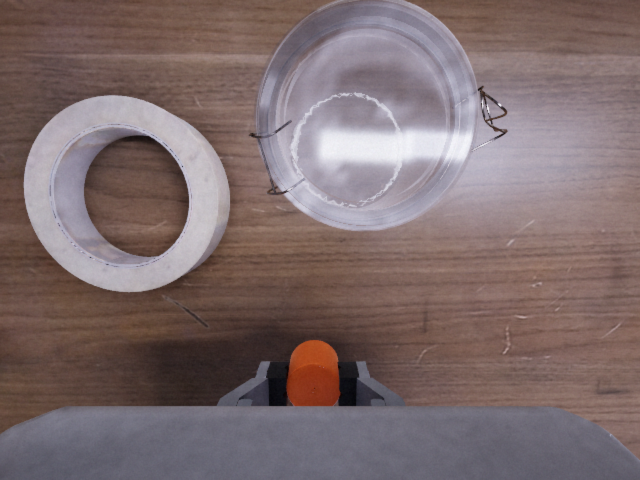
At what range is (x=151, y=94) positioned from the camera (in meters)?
0.198

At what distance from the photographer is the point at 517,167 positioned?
20.3 cm

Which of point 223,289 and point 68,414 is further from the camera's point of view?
point 223,289

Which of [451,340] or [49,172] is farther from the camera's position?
[451,340]

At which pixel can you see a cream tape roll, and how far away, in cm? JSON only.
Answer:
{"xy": [66, 206], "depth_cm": 19.3}

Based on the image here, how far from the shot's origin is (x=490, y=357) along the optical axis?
0.221 metres

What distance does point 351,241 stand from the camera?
210mm

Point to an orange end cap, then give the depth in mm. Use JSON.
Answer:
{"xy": [309, 385], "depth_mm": 150}

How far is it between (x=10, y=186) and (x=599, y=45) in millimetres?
384

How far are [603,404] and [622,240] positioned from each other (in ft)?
0.390

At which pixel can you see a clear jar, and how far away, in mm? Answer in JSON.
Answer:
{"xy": [402, 129], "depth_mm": 114}

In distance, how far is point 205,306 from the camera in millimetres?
217

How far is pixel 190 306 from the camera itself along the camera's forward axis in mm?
218

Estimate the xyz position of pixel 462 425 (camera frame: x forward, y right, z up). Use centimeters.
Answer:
(10.5, 4.8, -6.2)

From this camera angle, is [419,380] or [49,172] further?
[419,380]

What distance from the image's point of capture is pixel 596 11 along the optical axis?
18.9cm

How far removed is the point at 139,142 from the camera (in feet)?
0.664

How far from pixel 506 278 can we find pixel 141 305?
251 mm

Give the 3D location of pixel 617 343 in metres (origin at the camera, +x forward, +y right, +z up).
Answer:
(0.219, 0.207, -0.072)

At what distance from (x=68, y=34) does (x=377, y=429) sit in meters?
0.272
